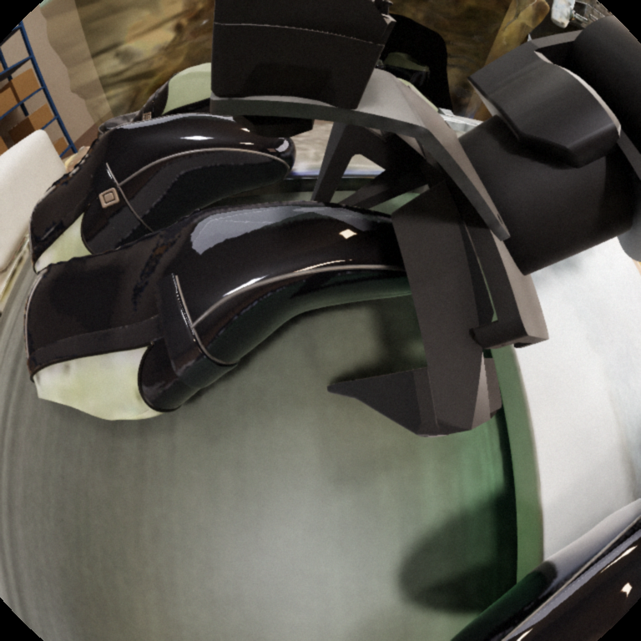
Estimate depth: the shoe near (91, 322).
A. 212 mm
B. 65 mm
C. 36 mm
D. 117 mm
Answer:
D
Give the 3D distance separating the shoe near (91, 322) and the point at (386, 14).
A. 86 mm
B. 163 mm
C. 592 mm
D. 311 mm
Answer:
B
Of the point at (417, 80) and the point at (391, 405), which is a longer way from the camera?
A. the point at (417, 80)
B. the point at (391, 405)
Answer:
A
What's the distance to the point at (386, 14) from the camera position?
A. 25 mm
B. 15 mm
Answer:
A
